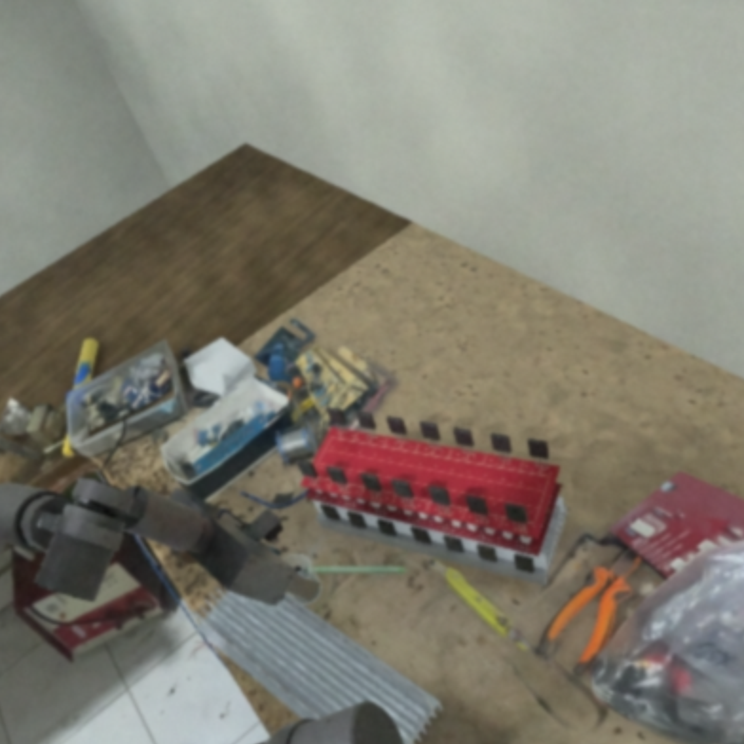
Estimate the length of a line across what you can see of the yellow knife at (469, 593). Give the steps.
Actual size ≈ 15.7 cm
Opposite edges: (431, 558), (528, 649)
Size in pixels = sqrt((528 - 431)^2 + (649 - 558)^2) = 133 px
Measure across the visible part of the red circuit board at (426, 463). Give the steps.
Actual size ≈ 29.5 cm
Opposite edges: (324, 441), (552, 492)
Size in pixels = sqrt((552 - 324)^2 + (492 - 441)^2) = 234 px
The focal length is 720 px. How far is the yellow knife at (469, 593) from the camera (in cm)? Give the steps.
Depth = focal length * actual size / size in pixels = 720 * 15.7 / 133 = 85.0 cm
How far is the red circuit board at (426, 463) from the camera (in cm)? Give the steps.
Depth = focal length * actual size / size in pixels = 720 * 29.5 / 234 = 90.8 cm
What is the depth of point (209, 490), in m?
1.06
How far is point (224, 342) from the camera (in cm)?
127.3
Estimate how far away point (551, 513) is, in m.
0.81
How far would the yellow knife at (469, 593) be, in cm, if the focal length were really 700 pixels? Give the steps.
Depth = focal length * actual size / size in pixels = 700 * 15.7 / 133 = 82.6 cm
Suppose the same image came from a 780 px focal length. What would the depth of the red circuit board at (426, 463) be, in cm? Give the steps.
Depth = focal length * actual size / size in pixels = 780 * 29.5 / 234 = 98.3 cm
